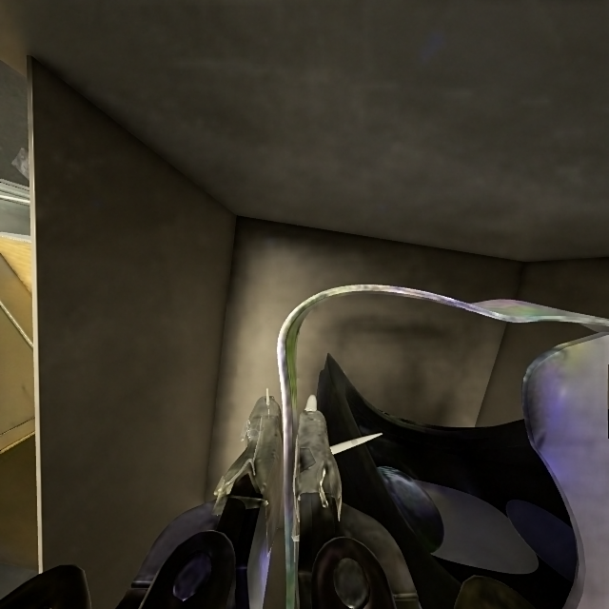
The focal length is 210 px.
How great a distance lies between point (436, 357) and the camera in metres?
0.27

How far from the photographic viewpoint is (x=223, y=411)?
288 mm

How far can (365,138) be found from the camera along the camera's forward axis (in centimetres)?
8.2

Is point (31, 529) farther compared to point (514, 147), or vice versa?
point (31, 529)

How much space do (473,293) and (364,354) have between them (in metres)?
0.15

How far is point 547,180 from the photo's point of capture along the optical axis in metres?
0.09

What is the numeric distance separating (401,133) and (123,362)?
0.18 metres

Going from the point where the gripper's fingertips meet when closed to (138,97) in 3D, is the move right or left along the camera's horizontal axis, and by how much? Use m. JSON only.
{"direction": "left", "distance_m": 0.059}

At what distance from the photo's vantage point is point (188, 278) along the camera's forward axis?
176mm

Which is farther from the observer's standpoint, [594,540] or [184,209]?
[184,209]

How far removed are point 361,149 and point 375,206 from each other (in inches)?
2.60

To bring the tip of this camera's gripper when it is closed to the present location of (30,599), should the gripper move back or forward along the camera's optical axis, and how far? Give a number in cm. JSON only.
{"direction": "back", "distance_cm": 4.8}

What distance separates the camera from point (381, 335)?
0.865 feet

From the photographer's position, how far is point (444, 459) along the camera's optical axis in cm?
15.1

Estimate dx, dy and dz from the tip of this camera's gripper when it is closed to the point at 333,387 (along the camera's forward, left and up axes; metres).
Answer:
(0.009, -0.016, 0.013)

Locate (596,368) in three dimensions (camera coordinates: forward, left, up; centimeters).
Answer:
(7.5, -10.4, -2.3)

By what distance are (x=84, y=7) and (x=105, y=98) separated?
1.64 inches

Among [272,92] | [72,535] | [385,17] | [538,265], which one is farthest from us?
[538,265]

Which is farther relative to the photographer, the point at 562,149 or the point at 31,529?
the point at 31,529

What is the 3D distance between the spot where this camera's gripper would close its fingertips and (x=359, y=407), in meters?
0.08

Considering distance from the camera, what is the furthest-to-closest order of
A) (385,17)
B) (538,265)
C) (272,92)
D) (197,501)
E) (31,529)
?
(31,529) > (197,501) > (538,265) > (272,92) > (385,17)

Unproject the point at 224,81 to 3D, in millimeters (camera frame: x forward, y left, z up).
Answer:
(67, 25, 71)

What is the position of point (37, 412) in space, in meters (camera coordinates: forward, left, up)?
(0.087, 0.111, -0.045)

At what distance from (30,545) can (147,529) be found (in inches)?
21.41

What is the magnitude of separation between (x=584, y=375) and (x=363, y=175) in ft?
0.40

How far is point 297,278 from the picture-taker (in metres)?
0.26

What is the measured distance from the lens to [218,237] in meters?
0.21
